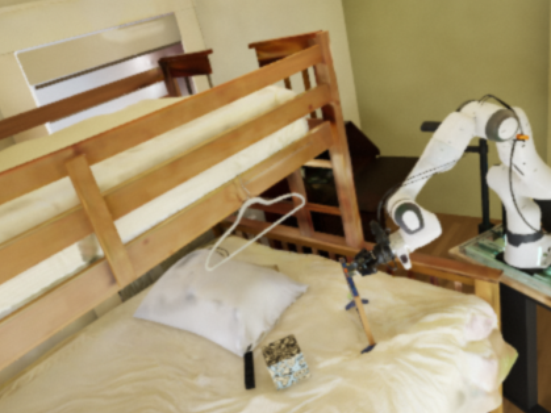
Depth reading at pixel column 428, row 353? ~5.0 feet
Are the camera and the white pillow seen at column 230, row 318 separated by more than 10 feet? no
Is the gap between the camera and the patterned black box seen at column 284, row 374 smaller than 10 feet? yes
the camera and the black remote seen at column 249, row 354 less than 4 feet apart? no
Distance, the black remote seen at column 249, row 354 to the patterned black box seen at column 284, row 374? ~0.7 feet
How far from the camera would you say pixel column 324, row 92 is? ~5.7 feet
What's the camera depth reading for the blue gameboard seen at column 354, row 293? ~5.2 feet
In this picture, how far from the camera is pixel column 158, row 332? ~6.6 feet
